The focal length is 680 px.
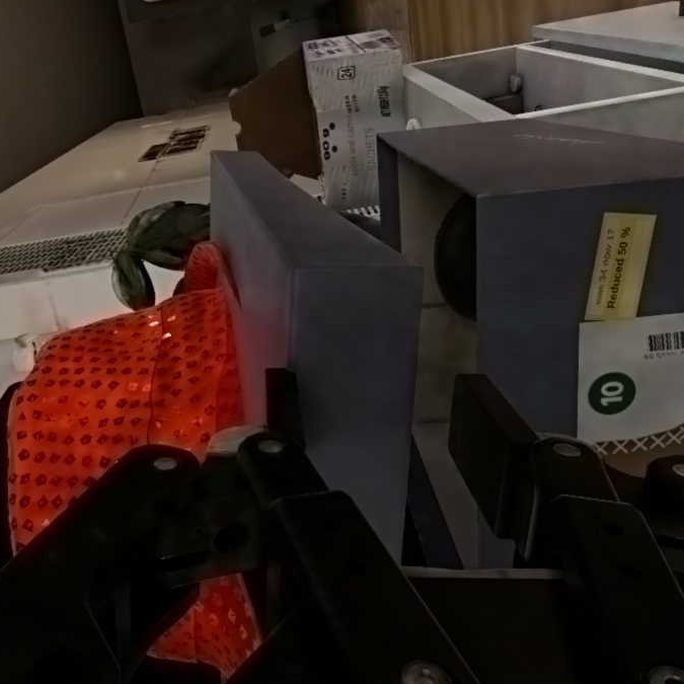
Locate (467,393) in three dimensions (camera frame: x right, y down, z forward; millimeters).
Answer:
(28, 11, 162)

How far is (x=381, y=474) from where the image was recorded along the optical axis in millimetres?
175

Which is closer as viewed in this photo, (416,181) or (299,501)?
(299,501)

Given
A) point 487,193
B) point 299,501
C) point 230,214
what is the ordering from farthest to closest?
point 230,214 → point 487,193 → point 299,501

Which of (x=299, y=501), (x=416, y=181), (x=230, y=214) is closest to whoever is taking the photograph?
(x=299, y=501)

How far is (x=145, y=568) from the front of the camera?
11.6 cm

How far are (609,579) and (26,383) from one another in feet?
0.843

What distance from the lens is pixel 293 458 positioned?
11.8 centimetres

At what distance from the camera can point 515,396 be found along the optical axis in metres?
0.293

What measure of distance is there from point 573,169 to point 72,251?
5.653 feet

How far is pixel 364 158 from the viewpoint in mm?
1087

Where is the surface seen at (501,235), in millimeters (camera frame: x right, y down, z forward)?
(59, -41, 267)

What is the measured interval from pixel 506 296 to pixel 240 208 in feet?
0.357

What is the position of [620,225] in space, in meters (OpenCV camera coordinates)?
(0.103, -0.045, 0.269)

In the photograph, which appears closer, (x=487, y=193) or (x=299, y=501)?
(x=299, y=501)

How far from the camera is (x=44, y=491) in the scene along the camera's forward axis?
9.91 inches

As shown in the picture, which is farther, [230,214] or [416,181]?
[416,181]

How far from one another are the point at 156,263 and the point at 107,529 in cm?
106.3

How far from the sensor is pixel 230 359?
0.278 metres

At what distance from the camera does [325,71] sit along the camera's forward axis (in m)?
1.000

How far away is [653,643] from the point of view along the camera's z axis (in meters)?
0.081

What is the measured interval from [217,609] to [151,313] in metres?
0.151

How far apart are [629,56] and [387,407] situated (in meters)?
1.171
